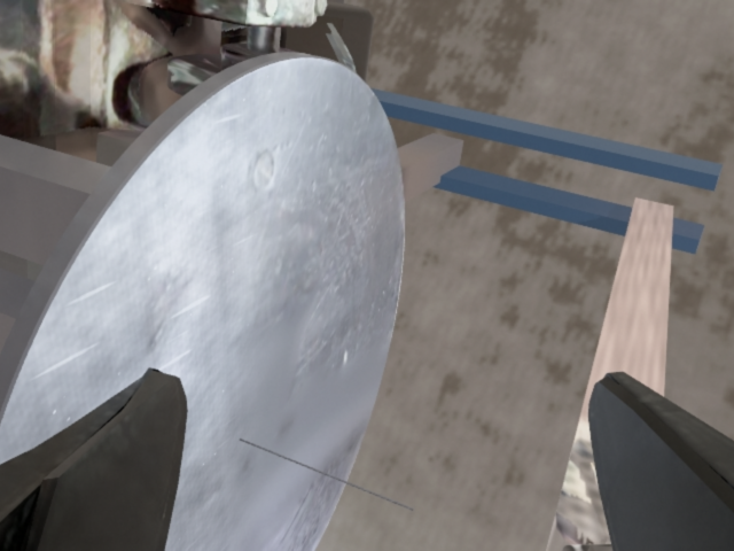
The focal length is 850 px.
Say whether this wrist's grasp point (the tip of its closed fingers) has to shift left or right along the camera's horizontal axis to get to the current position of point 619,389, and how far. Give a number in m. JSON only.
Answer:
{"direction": "right", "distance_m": 0.037}

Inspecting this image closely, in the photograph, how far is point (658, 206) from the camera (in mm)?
889

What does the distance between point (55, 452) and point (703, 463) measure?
0.261ft

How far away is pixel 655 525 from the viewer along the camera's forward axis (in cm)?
11.5

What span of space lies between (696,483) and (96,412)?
0.267 ft

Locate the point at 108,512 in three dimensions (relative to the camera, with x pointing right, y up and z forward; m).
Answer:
(-0.034, -0.031, 0.111)

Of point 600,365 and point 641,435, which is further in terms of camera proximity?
point 600,365

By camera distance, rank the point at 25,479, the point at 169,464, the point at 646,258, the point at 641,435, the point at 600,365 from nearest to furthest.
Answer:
the point at 25,479
the point at 641,435
the point at 169,464
the point at 600,365
the point at 646,258

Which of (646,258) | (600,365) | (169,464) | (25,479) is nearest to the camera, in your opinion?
(25,479)

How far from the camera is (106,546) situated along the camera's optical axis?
0.111 metres

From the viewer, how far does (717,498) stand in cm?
9.3

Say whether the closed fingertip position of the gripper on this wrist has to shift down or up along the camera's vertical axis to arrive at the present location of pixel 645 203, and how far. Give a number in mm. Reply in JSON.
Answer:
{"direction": "up", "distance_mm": 91}

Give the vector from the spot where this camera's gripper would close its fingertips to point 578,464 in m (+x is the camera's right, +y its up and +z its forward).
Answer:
(0.093, -0.070, 0.240)

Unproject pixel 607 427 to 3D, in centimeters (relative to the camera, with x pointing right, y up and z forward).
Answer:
(3.9, -2.5, 13.9)

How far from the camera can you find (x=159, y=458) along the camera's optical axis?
13.6 centimetres

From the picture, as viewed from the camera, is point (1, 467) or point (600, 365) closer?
point (1, 467)

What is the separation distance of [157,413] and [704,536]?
0.265ft

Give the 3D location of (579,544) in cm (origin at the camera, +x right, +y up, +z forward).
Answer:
(8.0, -10.1, 31.9)

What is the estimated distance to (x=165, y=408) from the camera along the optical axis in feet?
0.455

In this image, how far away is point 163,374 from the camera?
0.473 feet

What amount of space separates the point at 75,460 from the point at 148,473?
0.030 metres

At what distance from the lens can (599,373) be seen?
478 mm

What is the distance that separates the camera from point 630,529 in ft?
0.418

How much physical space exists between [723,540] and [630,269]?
0.602 meters

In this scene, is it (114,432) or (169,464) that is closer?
(114,432)

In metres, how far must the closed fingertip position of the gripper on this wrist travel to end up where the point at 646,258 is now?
0.604
